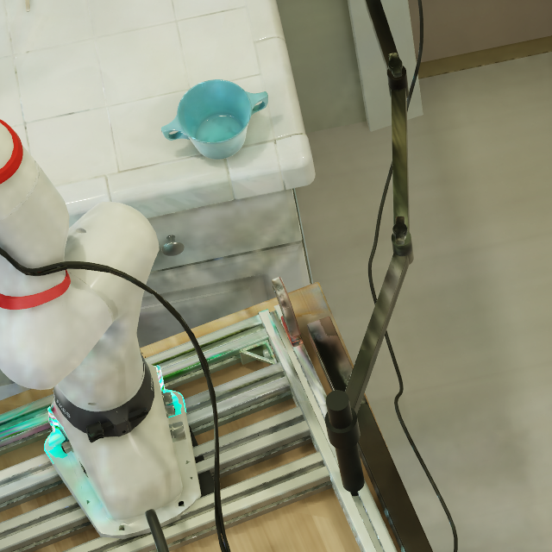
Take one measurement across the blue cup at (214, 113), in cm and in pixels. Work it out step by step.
Physical size ≈ 9.8 cm
Edge pixels: (195, 146), (234, 82)
Apparent size = √((234 − 195)² + (146 − 82)²) = 75 px
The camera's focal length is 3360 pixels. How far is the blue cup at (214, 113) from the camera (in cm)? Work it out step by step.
Depth = focal length × physical size / apparent size = 3360 × 9.8 / 75 = 439.0 cm
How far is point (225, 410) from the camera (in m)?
4.28
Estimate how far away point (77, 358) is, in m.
3.96
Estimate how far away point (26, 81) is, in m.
4.47
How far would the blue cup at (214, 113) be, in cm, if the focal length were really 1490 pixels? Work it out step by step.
Depth = focal length × physical size / apparent size = 1490 × 9.8 / 75 = 194.7 cm
